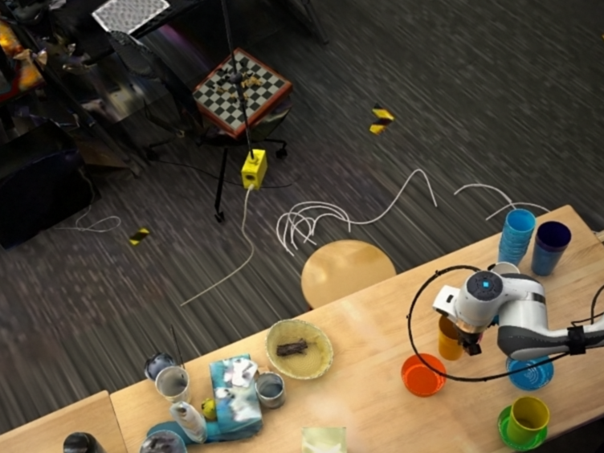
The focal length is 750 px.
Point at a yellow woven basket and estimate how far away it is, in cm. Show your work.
Location: (320, 357)
Opposite edges: (266, 333), (330, 365)
Size in pixels = sqrt((330 - 266)^2 + (365 - 333)^2) = 72 px
Actual size ≈ 20.1 cm
Distance = focal length * actual size / size in pixels = 750 * 20.1 / 72 = 209.4 cm
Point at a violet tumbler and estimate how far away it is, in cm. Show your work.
Location: (557, 237)
Opposite edges: (535, 236), (571, 236)
Size in pixels = 571 - 535 = 36 px
Actual size ≈ 9.7 cm
Distance = focal length * actual size / size in pixels = 750 * 9.7 / 36 = 202.1 cm
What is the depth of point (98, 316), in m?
3.481
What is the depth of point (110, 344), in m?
3.390
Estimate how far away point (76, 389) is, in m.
3.296
